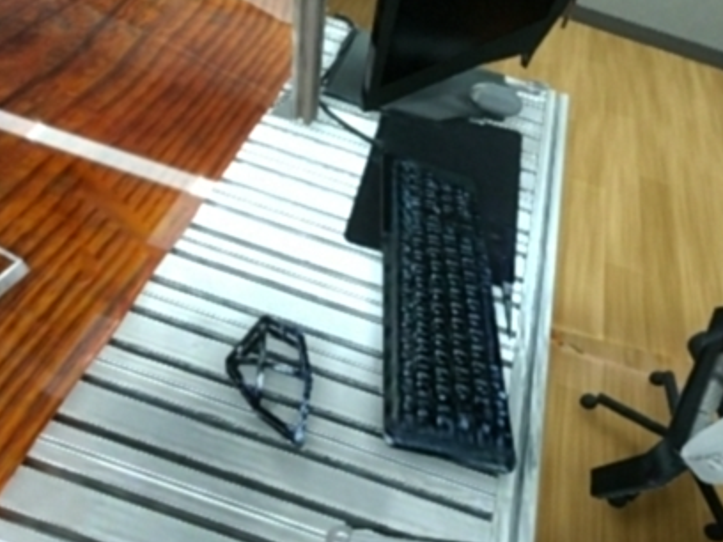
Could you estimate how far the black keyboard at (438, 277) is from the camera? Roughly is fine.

48 cm

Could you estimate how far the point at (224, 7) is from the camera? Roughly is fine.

77 cm

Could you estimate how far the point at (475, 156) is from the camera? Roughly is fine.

65 cm

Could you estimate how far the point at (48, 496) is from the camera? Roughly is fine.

30 cm

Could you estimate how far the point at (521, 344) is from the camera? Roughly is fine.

47 cm

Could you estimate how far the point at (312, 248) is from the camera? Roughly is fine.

50 cm

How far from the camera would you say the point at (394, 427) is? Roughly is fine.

36 cm

